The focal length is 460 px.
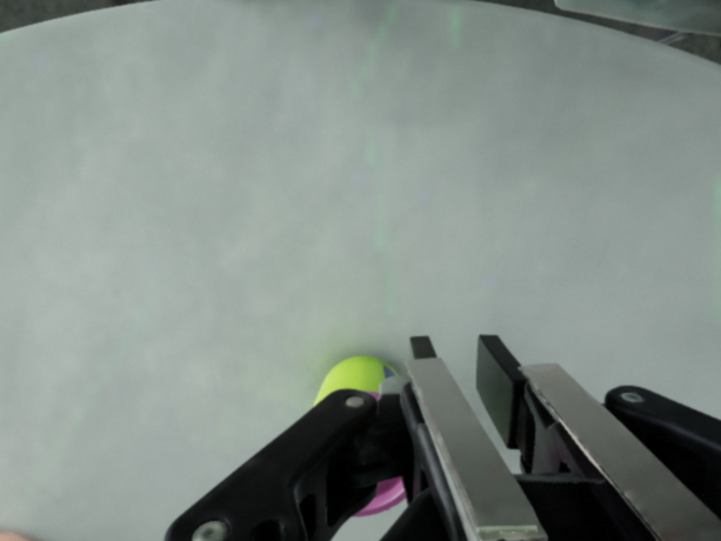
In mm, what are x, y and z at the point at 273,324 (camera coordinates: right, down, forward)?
(-40, 24, 212)

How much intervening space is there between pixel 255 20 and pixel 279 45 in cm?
1.3

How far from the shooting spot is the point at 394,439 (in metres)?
0.116

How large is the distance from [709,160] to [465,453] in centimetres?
19.3

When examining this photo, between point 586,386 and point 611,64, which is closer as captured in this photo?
point 611,64

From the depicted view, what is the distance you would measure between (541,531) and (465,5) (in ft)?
0.616

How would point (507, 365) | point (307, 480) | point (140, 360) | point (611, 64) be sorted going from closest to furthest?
point (307, 480) → point (507, 365) → point (611, 64) → point (140, 360)

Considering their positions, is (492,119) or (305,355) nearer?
(492,119)

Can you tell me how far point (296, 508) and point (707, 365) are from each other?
221 millimetres

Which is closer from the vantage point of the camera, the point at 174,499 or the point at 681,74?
the point at 681,74

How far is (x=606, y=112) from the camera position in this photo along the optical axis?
0.194 meters

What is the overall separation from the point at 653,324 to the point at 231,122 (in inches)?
8.24

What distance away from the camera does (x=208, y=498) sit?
0.274ft

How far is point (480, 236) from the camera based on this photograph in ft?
0.670

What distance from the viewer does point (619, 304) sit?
0.692ft

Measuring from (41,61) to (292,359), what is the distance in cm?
16.3

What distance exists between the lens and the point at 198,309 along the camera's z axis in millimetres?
211

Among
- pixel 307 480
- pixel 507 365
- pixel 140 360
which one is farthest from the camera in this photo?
pixel 140 360

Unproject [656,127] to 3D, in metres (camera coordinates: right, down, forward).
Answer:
(0.126, -0.061, 0.195)

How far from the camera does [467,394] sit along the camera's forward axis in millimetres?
220

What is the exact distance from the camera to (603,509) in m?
0.077

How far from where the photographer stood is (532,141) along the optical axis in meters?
0.196

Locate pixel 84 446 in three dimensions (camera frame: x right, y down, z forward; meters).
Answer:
(-0.133, 0.085, 0.225)
